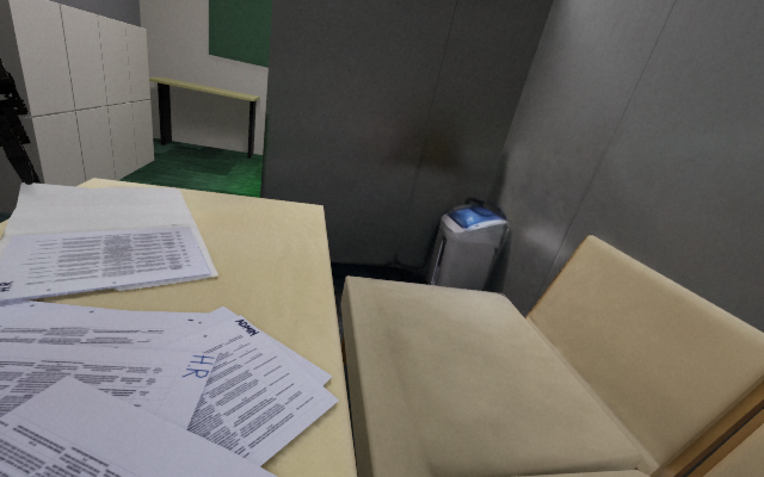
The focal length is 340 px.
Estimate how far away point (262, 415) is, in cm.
37.3
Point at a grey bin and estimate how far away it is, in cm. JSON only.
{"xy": [473, 240], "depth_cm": 190.9}
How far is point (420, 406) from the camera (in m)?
0.84
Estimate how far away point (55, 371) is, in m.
0.36
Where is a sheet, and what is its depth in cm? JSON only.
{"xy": [134, 261], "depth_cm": 58.2}
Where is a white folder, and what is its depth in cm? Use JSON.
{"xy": [96, 211], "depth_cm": 71.6}
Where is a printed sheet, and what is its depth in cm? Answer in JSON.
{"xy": [129, 323], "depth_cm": 45.5}
